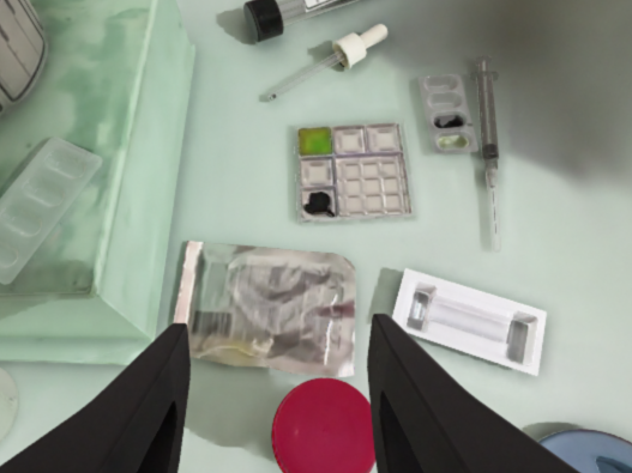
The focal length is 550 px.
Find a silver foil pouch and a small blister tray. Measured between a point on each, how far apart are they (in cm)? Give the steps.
Silver foil pouch: at (313, 319), depth ≈ 32.1 cm
Small blister tray: at (456, 123), depth ≈ 38.0 cm
Gap across the image ≈ 15.8 cm
Depth gap = 38.0 - 32.1 = 5.9 cm
Straight-line distance = sqrt(gap across the image^2 + depth gap^2) = sqrt(15.8^2 + 5.9^2) = 16.9 cm
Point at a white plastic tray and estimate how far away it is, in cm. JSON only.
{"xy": [423, 293], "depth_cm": 32.9}
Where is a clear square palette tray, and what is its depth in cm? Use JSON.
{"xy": [338, 174], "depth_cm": 37.1}
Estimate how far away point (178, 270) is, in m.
0.35
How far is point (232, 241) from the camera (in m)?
0.35
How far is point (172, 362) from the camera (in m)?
0.10
